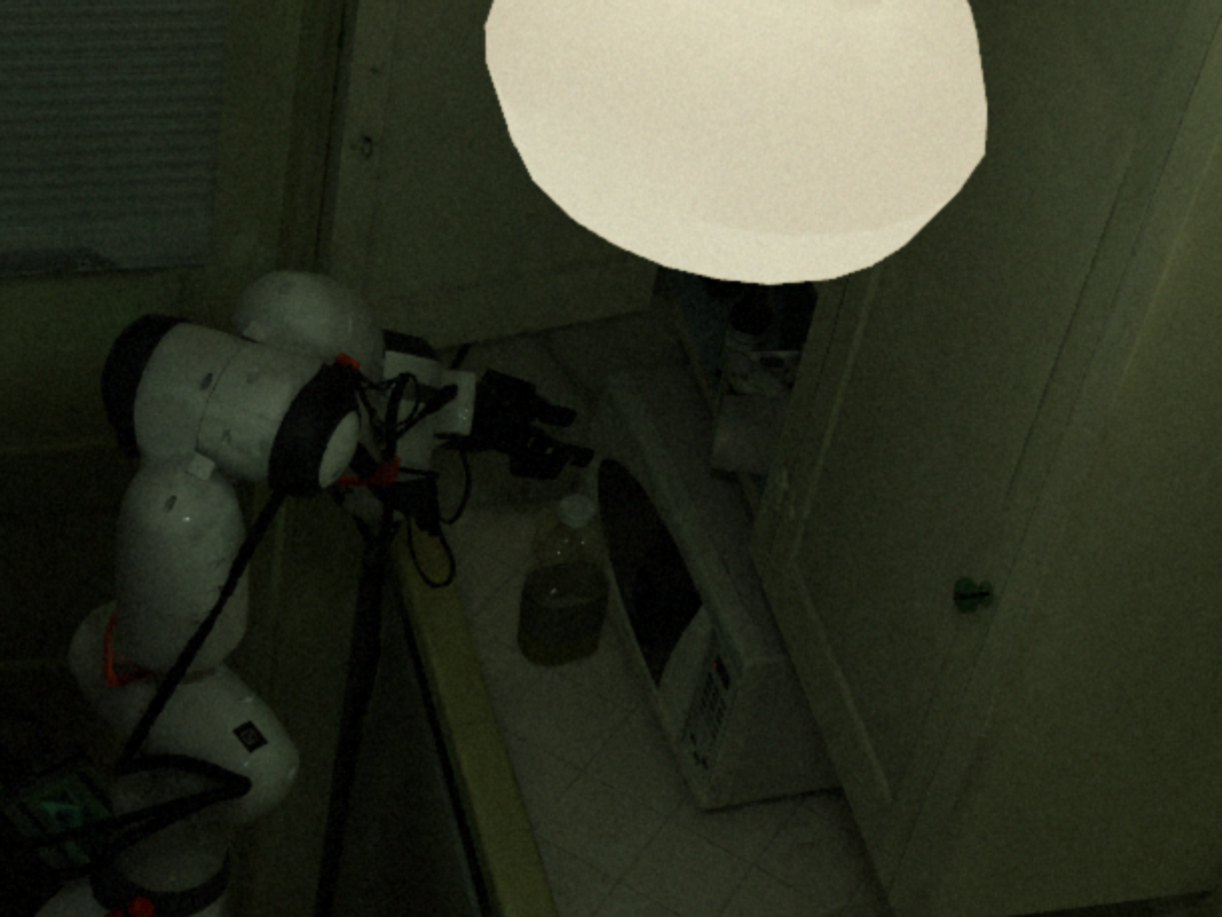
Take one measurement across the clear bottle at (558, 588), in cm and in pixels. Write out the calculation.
Physical size ≈ 9.5 cm
Opposite edges: (524, 584), (607, 595)
Size in the image = √((607 − 524)² + (595 − 584)²) = 84 px
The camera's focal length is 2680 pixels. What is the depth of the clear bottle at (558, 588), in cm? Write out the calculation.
Depth = focal length × physical size / size in the image = 2680 × 9.5 / 84 = 303.1 cm
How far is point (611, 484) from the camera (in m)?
3.054
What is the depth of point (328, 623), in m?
3.281
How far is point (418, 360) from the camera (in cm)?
258.1
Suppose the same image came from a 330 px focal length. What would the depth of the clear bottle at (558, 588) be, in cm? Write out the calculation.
Depth = focal length × physical size / size in the image = 330 × 9.5 / 84 = 37.3 cm
